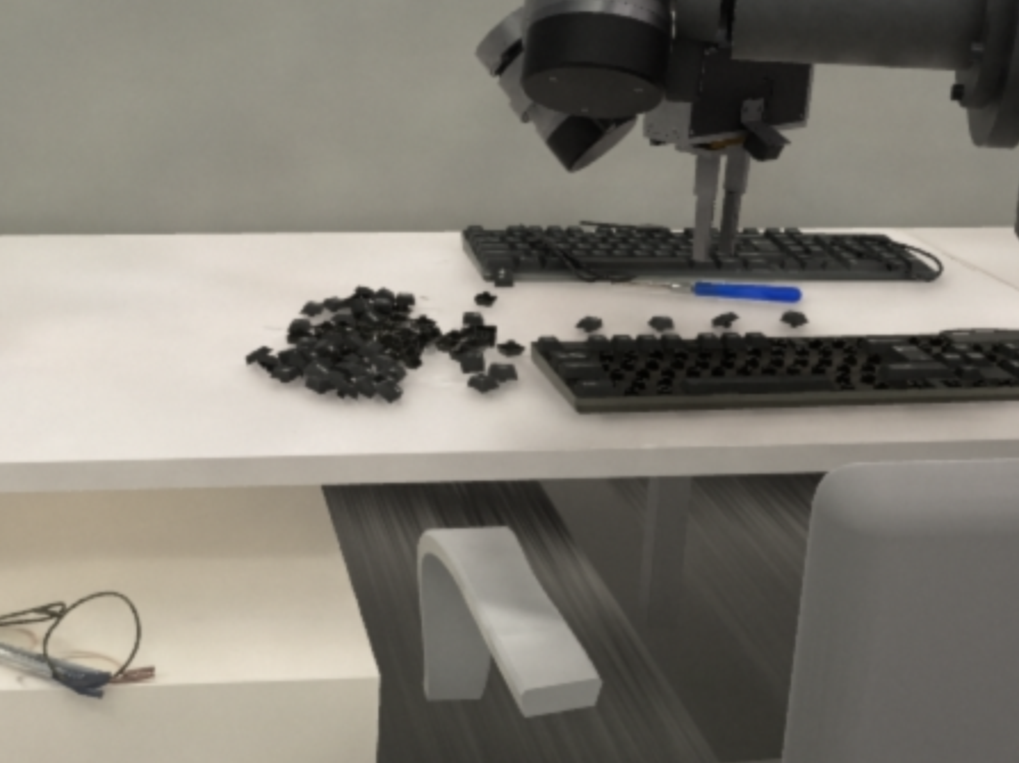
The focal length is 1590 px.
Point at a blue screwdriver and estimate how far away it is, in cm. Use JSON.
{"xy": [760, 290], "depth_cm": 144.1}
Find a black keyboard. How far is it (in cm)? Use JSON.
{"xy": [995, 356], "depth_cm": 126.4}
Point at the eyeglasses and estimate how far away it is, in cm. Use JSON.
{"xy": [74, 679], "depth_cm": 98.9}
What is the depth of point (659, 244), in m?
1.56
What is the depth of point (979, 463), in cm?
53.8
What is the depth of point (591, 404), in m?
1.15
